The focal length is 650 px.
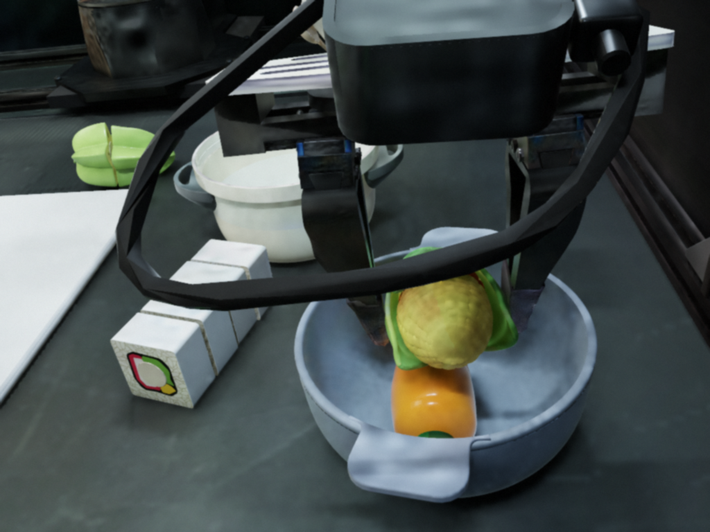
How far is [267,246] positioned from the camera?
0.392 metres

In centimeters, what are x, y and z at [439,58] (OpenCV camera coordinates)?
(1.6, -3.8, 12.0)

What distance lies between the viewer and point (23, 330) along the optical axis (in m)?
0.370

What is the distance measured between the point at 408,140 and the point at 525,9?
0.110ft

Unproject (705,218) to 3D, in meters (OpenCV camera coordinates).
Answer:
(0.202, -0.027, 0.374)

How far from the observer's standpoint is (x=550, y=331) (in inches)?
11.45

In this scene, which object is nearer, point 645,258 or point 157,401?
point 157,401

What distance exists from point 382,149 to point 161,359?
19.5 centimetres

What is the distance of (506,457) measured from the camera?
222mm

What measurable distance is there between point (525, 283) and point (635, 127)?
11.55 inches

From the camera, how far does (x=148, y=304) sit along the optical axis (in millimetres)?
325

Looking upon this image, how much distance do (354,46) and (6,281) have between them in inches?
14.73

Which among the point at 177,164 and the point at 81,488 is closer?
the point at 81,488

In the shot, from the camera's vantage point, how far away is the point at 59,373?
1.137 ft

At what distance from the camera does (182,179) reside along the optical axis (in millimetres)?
421

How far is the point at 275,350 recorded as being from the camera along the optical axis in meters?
0.343

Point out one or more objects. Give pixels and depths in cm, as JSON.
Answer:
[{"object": "white segmented block", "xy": [258, 258], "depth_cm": 35.3}]

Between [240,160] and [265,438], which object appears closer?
[265,438]
